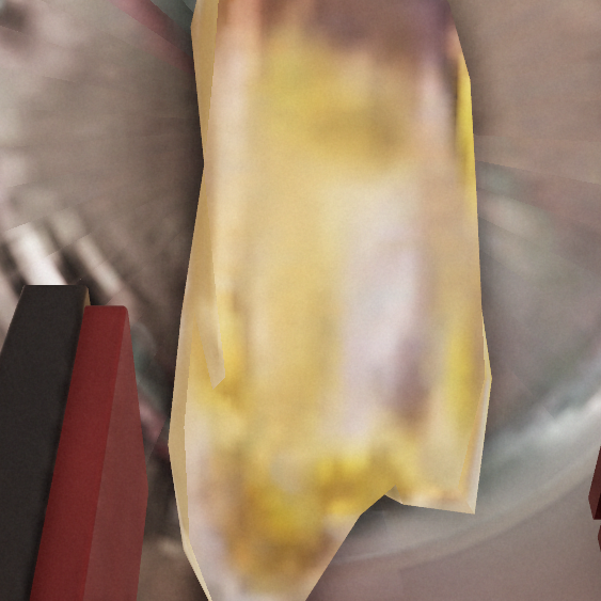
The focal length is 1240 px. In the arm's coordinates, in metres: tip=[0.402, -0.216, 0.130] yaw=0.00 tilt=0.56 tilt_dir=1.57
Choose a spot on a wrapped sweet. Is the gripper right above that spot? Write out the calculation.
Wrapped sweet: at (278, 316)
Spot straight below the gripper: (349, 320)
Gap right in the picture: about -0.008 m
Gap up in the picture: about 0.001 m
Picture right, in the arm's axes = (cos(yaw), sin(yaw)) = (cos(0.00), sin(0.00)) = (1.000, 0.000)
Picture up, in the arm's axes = (-sin(yaw), cos(yaw)) = (0.000, 1.000)
Move = gap right * picture right + gap up * picture up = -0.008 * (1.000, 0.000) + 0.001 * (0.000, 1.000) = (-0.008, 0.001) m
Target = tip + move = (0.402, -0.216) + (-0.008, 0.001) = (0.394, -0.215) m
Distance to move = sqrt((-0.008)^2 + 0.001^2) = 0.008 m
Lined up (within 0.02 m)? 0.008 < 0.02, so yes
